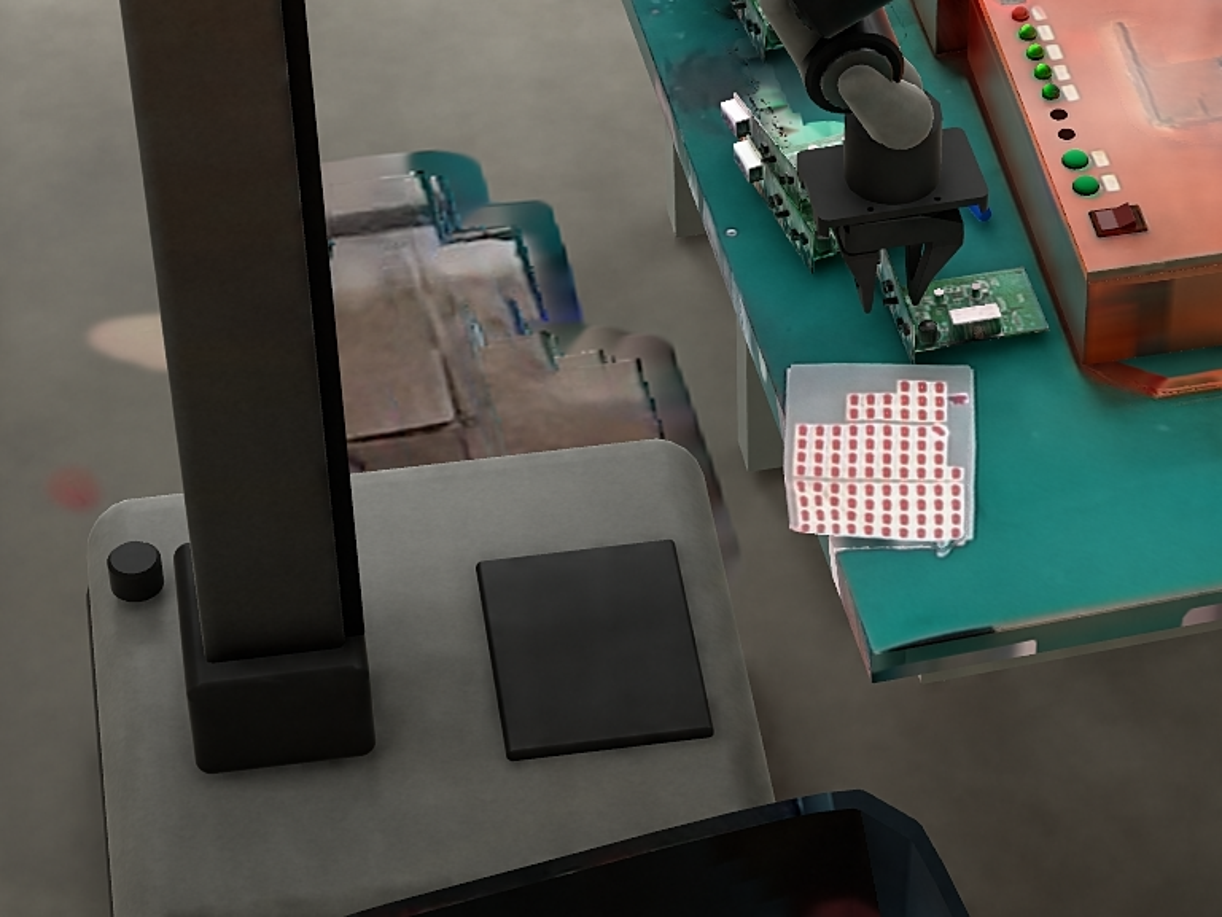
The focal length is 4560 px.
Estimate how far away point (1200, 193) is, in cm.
271.5
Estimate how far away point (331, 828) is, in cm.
320.5
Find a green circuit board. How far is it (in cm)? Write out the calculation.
Position in the image: (937, 314)
Edges: (889, 308), (1027, 274)
Size in the image = sqrt((1027 - 889)^2 + (308 - 274)^2) = 142 px
Real size ≈ 8.7 cm
Depth = focal length * real size / size in the image = 4560 * 8.7 / 142 = 279.4 cm
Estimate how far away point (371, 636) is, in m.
3.340
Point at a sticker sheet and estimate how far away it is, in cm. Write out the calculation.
Position in the image: (844, 452)
Edges: (784, 452), (967, 457)
Size in the image = sqrt((967 - 784)^2 + (457 - 452)^2) = 183 px
Real size ≈ 10.7 cm
Depth = focal length * real size / size in the image = 4560 * 10.7 / 183 = 266.6 cm
